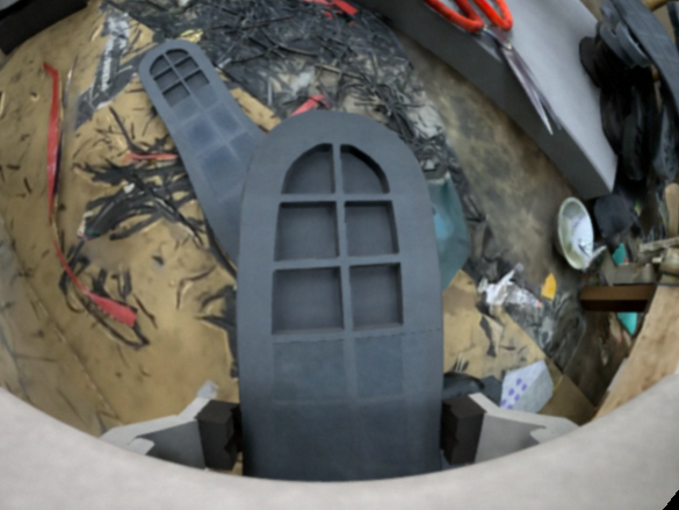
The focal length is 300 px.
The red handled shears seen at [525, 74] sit 0.23 m from the camera.
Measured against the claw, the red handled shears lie right.
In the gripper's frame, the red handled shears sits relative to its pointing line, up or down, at 0.23 m up.
